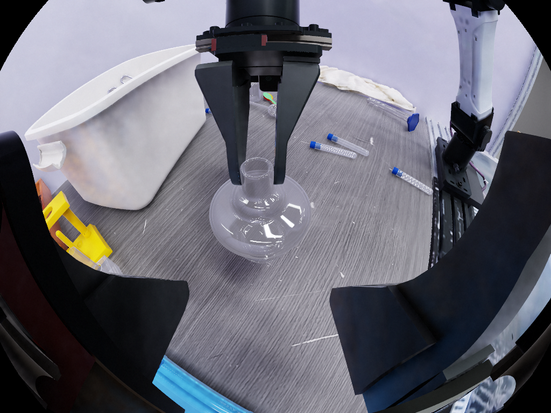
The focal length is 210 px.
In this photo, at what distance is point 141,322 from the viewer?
6.4cm

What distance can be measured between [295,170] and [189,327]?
26.8cm

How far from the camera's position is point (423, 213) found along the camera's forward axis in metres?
0.286

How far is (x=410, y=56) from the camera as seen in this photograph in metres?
0.450

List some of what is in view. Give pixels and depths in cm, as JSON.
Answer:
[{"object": "clear test tube", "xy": [346, 144], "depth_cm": 37.4}, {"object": "clear graduated cylinder", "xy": [410, 121], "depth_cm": 42.8}, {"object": "clear glass container", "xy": [254, 221], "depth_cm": 13.5}, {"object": "cream cloth", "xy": [375, 91], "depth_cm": 55.9}, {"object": "capped test tube", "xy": [412, 182], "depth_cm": 31.8}, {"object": "white plastic tub", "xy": [112, 150], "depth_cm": 18.8}]

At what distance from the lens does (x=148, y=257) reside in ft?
0.766

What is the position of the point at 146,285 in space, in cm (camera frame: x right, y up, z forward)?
(-5.3, -3.2, 7.1)

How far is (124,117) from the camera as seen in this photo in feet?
0.609

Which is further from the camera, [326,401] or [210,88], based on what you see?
[326,401]

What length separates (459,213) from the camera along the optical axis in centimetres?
28.7

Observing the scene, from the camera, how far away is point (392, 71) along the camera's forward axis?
52.2cm

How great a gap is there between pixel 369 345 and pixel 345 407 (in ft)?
0.558

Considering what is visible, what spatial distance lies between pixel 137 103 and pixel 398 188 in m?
0.410

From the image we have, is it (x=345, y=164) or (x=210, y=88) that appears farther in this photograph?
(x=345, y=164)

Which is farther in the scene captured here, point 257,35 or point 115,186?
point 115,186

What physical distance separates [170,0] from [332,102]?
0.577m

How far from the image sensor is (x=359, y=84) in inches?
22.32

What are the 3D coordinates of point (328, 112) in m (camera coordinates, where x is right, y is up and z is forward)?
(0.132, 0.235, 0.480)
